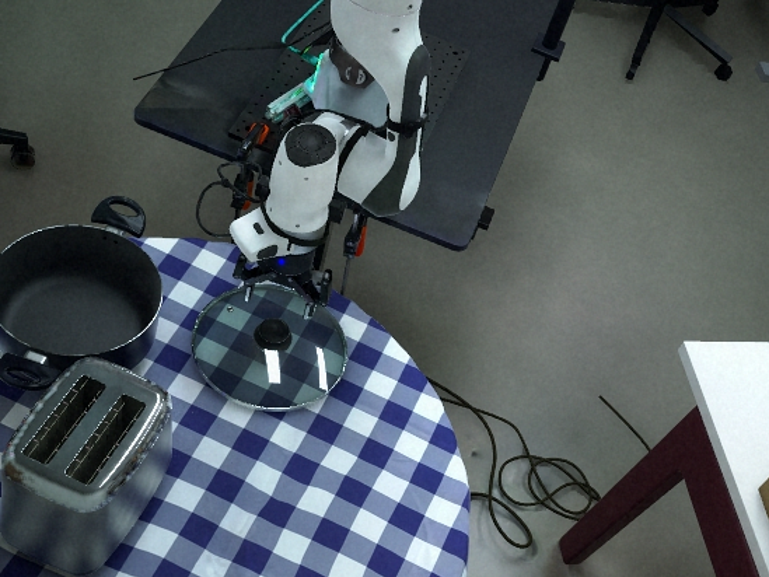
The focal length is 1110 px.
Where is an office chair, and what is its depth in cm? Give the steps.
Location: (27, 153)
Edge pixels: (9, 130), (28, 169)
Span in pixels = √((28 − 9)² + (169 − 130)²) = 43 px
Real span ≈ 11.5 cm
Depth = focal length × real span ÷ span in pixels = 1110 × 11.5 ÷ 43 = 296.9 cm
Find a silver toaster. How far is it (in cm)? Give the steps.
Location: (49, 469)
Edge pixels: (30, 555), (135, 372)
Span in pixels = √((135 − 30)² + (555 − 372)²) = 211 px
Real span ≈ 27.1 cm
Depth = focal length × real span ÷ span in pixels = 1110 × 27.1 ÷ 211 = 142.6 cm
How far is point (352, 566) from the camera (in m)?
1.59
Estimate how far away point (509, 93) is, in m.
2.13
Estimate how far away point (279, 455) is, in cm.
166.5
